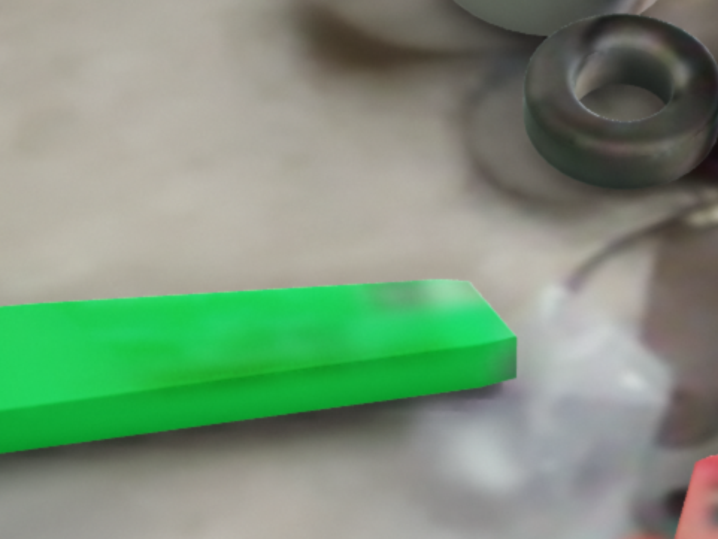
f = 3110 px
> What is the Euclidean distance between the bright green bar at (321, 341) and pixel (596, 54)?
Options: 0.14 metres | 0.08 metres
0.08 metres
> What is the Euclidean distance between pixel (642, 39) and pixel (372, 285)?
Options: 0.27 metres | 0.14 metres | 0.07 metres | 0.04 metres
0.07 metres
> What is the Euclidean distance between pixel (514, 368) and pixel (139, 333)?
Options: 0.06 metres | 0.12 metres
0.06 metres
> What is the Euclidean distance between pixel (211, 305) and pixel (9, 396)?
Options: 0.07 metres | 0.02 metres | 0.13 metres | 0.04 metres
0.04 metres
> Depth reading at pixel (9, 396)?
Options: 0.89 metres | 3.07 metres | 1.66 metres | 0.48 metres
0.48 metres
